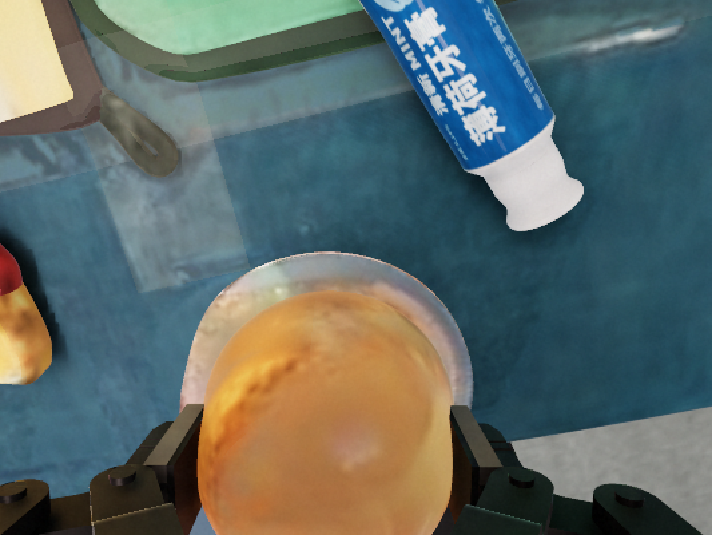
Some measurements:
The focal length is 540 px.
**How much distance separates the camera from the spot at (146, 122)? (Unit: cm)**
21.4

**Camera distance of the toothpaste tube seen at (485, 80)? (Unit: cm)**
17.8

**Measure how far the toothpaste tube seen at (485, 80) and the green towel seen at (278, 59) are from each other. (Unit: cm)**
8.0

**Between the spot at (279, 439) and the spot at (261, 286), what's the distance? (Unit: cm)**
5.3

**Is the spot at (257, 237) more than 50 cm from where the picture was taken?**
no

**Work out whether the spot at (535, 145) or the spot at (261, 286) is the more distant one.**
spot at (535, 145)

**From the camera, how far is the green towel seen at (278, 59)? (Unit: cm)**
20.7

**please estimate depth for the spot at (641, 385)
(Unit: cm)**
26.8

